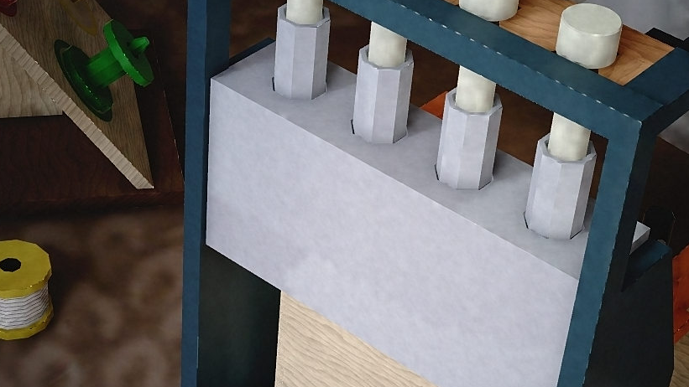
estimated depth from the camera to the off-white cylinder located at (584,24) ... 644mm
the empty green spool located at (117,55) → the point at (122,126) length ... 66mm
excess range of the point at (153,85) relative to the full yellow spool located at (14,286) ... 220mm
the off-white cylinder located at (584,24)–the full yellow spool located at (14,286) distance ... 441mm
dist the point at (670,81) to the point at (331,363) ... 305mm
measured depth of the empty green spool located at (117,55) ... 1048mm
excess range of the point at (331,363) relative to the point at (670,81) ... 240mm
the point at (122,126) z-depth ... 1099mm
